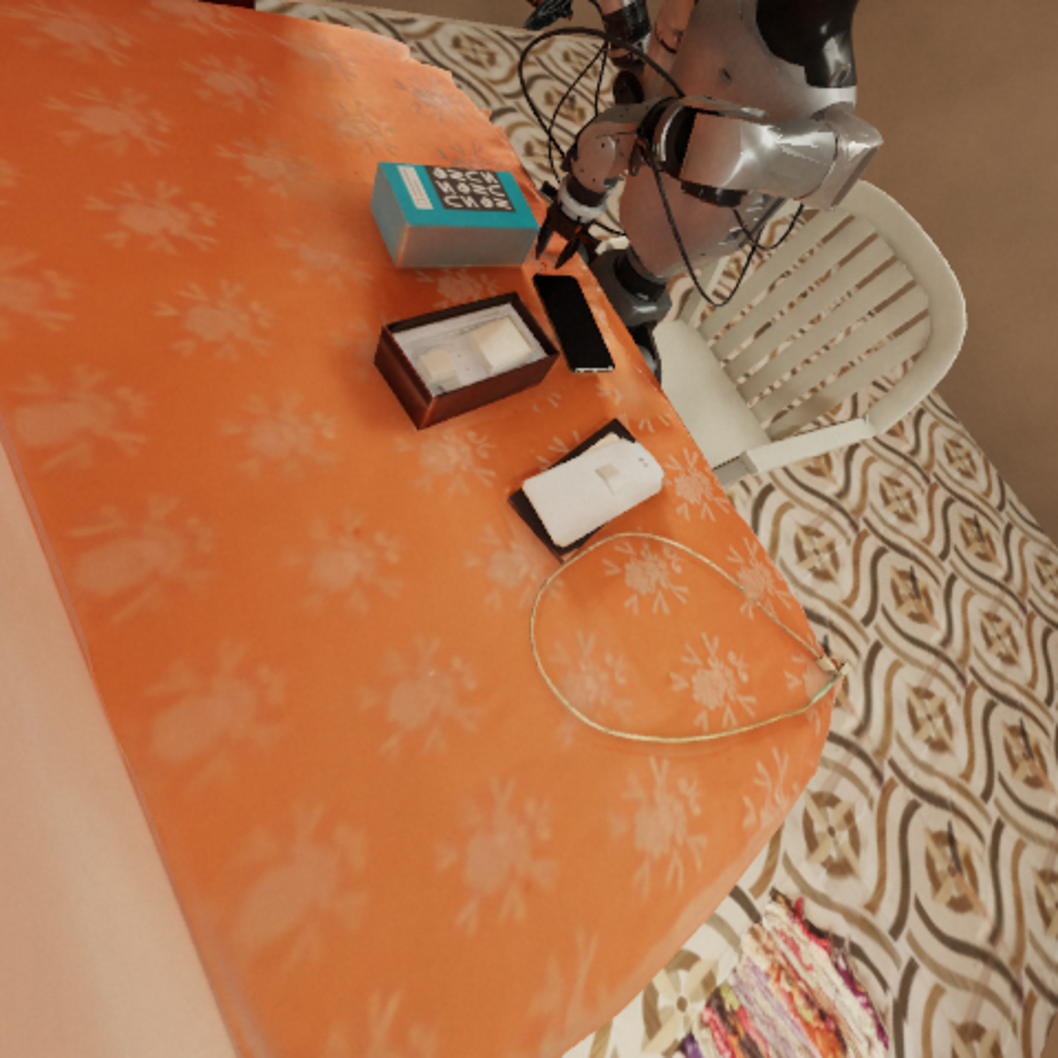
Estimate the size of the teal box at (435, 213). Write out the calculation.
Actual size ~ 20.2 cm
Opposite edges: (373, 213), (532, 213)
Apparent size = 532 - 373 = 159 px
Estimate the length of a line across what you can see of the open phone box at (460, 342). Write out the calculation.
Actual size ~ 11.1 cm
Opposite edges: (447, 308), (484, 405)
Apparent size = sqrt((484 - 447)**2 + (405 - 308)**2) = 104 px
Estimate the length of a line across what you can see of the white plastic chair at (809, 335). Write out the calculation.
Actual size ~ 45.7 cm
Opposite edges: (764, 264), (873, 435)
Apparent size = sqrt((873 - 764)**2 + (435 - 264)**2) = 203 px
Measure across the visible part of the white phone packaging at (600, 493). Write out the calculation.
Actual size ~ 8.3 cm
Opposite edges: (579, 456), (614, 516)
Apparent size = sqrt((614 - 579)**2 + (516 - 456)**2) = 69 px
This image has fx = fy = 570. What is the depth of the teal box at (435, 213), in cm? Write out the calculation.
Distance from the camera = focal length * actual size / apparent size = 570 * 20.2 / 159 = 72.4 cm
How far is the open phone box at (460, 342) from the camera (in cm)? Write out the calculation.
Distance from the camera = focal length * actual size / apparent size = 570 * 11.1 / 104 = 60.8 cm
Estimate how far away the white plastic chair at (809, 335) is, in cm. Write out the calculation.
Distance from the camera = focal length * actual size / apparent size = 570 * 45.7 / 203 = 128.3 cm
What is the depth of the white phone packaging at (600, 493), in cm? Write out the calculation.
Distance from the camera = focal length * actual size / apparent size = 570 * 8.3 / 69 = 68.6 cm
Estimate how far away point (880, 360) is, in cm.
116.4
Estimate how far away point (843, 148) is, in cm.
54.3
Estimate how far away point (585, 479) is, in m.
0.650
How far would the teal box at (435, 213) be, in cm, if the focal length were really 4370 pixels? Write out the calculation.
Distance from the camera = focal length * actual size / apparent size = 4370 * 20.2 / 159 = 555.2 cm
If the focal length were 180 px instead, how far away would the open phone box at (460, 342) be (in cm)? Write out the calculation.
Distance from the camera = focal length * actual size / apparent size = 180 * 11.1 / 104 = 19.2 cm
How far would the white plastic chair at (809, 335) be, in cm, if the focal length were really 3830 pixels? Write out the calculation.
Distance from the camera = focal length * actual size / apparent size = 3830 * 45.7 / 203 = 862.2 cm
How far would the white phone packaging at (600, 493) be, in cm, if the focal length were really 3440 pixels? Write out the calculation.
Distance from the camera = focal length * actual size / apparent size = 3440 * 8.3 / 69 = 413.8 cm
